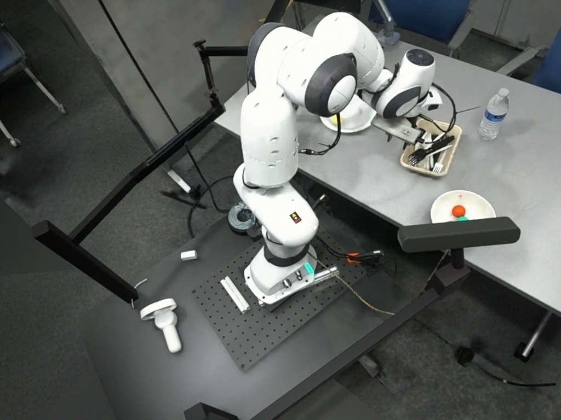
Question: Quick check: how far is the white hand controller at <167, 322> from the spot at <316, 47>? (in centimeters) Roughly is fine. Don't use digits.
Answer: eighty-nine centimetres

Question: Give an estimate of the distance between the clear plastic water bottle at <489, 129> and the spot at <230, 40>. (in centimeters) Roughly is fine. Don't use digits.
Answer: one hundred fifty-four centimetres

Question: What's the z-distance of the white hand controller at <167, 322> from the camera? (in centimeters) Roughly is fine. Don't use digits.
Answer: one hundred twenty-one centimetres

Question: Find the depth of the clear plastic water bottle at <489, 129>. (in centimeters) Roughly is fine. Don't use digits.
Answer: one hundred thirty-six centimetres

Question: In this picture, how far from the camera is the spot at <124, 79>? (in centimeters) Roughly is fine. Don't use digits.
Answer: one hundred ninety-three centimetres

Question: Need the closer of the spot at <224, 13> and the spot at <98, 3> to the camera.
Answer: the spot at <98, 3>

Question: Which is at less depth: the spot at <230, 40> or the spot at <316, 47>?
Answer: the spot at <316, 47>

